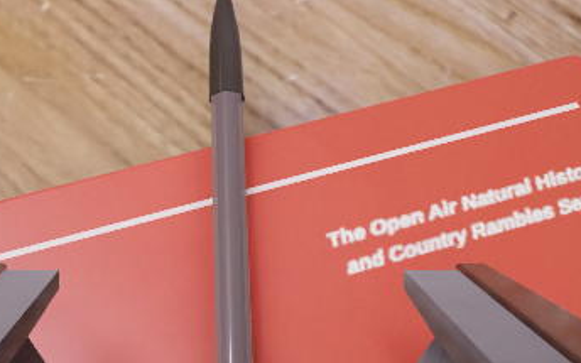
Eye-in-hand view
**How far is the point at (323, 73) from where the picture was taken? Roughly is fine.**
10 inches

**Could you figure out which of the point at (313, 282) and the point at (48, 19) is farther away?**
The point at (48, 19)

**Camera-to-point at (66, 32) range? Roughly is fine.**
10 inches

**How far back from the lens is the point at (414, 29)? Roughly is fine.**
10 inches

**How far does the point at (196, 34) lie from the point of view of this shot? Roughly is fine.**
10 inches

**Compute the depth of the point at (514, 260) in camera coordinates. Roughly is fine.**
8 inches

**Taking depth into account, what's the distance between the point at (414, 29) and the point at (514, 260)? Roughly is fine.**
4 inches

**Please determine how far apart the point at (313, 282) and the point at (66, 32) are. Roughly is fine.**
4 inches

